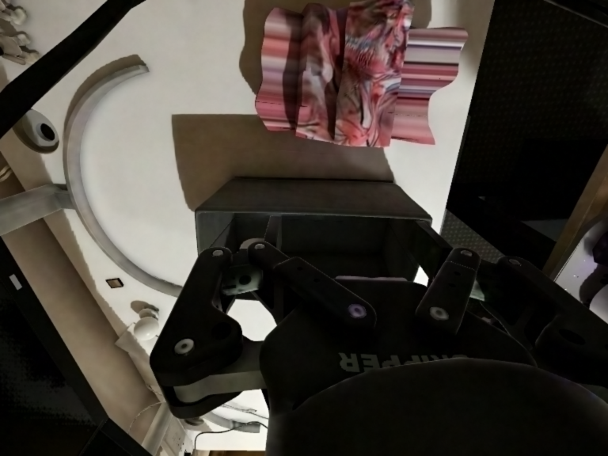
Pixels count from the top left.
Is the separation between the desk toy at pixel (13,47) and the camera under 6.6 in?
No
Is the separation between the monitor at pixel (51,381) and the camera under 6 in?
No
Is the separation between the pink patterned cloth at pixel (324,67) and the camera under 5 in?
No
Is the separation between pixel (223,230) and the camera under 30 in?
Yes
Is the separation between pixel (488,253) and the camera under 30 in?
No
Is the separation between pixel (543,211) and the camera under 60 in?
Yes
